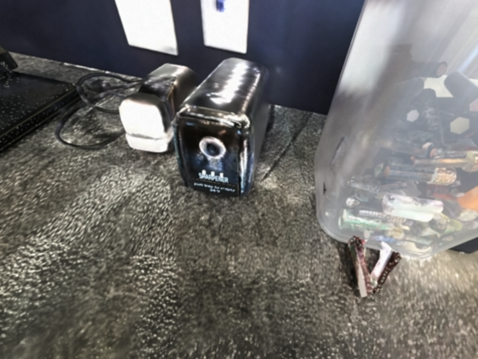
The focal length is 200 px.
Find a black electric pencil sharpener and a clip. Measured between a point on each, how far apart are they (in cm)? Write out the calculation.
Black electric pencil sharpener: at (206, 158), depth ~ 19.9 cm
Clip: at (355, 248), depth ~ 19.8 cm
Difference in the image plane ~ 17.1 cm
Depth difference = 19.9 - 19.8 = 0.1 cm
Total distance = sqrt(difference in the image plane**2 + depth difference**2) = sqrt(17.1**2 + 0.1**2) = 17.1 cm
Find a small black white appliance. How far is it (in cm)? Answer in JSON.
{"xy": [157, 116], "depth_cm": 23.4}
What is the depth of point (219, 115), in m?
0.173
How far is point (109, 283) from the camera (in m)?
0.171
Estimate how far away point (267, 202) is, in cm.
24.9
